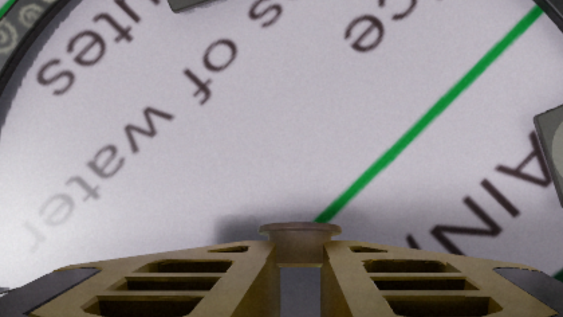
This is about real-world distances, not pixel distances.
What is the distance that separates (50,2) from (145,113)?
0.075ft

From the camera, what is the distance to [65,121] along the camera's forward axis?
139 millimetres

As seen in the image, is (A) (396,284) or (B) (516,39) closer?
(A) (396,284)

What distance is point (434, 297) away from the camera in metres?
0.085

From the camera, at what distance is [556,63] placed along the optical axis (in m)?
0.136

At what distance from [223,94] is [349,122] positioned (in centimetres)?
2.1

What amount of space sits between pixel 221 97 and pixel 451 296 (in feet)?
0.212

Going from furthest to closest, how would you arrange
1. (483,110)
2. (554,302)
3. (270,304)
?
(483,110) > (270,304) > (554,302)

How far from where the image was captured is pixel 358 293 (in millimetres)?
86

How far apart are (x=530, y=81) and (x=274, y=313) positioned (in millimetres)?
57

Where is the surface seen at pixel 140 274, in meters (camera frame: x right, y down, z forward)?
(-0.017, 0.014, 0.098)

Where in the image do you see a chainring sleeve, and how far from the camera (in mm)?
[308, 251], 123 mm

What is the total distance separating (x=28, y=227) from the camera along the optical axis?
139 mm

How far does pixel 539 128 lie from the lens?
0.133 metres

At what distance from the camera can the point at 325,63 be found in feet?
0.450

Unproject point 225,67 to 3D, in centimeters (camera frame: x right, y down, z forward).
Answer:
(-0.9, -1.5, 13.8)

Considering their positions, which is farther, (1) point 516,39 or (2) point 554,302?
(1) point 516,39

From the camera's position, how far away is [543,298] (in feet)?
0.271
